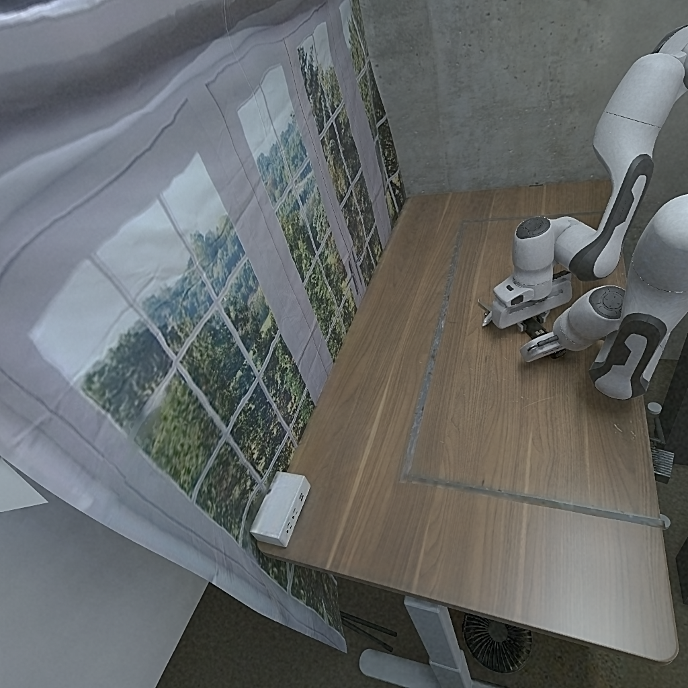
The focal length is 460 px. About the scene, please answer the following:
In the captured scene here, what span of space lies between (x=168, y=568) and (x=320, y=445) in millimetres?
954

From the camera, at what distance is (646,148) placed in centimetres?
87.6

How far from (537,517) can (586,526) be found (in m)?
0.08

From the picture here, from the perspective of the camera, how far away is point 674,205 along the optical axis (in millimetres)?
599

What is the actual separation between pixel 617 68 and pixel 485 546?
1445 millimetres

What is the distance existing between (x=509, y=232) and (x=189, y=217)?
1162 millimetres

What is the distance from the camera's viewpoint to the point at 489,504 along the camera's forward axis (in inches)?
34.99

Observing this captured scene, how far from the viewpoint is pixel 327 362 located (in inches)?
49.22

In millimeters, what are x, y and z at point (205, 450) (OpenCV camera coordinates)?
(-236, 181, 774)

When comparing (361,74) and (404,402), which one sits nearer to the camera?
(404,402)

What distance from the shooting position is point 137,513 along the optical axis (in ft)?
1.95

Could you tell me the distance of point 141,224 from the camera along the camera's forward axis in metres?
0.60

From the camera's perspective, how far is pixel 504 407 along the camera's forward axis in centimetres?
103.9

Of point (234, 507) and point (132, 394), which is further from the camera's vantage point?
point (234, 507)

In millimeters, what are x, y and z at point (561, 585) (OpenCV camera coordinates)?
(363, 404, 762)

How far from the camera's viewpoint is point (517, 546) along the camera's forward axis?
82.3cm

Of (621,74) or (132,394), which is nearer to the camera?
(132,394)
